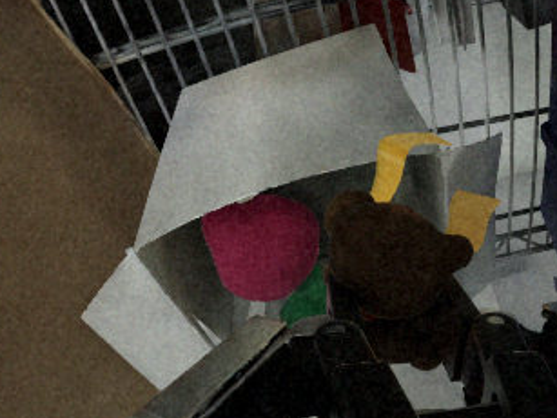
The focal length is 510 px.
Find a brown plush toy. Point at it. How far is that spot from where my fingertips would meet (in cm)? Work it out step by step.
Where the fingertips would meet: pixel (387, 298), depth ≈ 16.9 cm
Brown plush toy: pixel (418, 257), depth ≈ 13.7 cm
Forward = object depth − fingertip depth = 13.7 − 16.9 = -3.2 cm
Right of the fingertips ≈ 0.3 cm
Down from the fingertips ≈ -1.7 cm
Straight-line distance = √(forward² + right² + down²) = √((-3.2)² + 0.3² + (-1.7)²) = 3.6 cm
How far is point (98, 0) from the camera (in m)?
0.625
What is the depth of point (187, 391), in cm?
9.2
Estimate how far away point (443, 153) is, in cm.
19.8
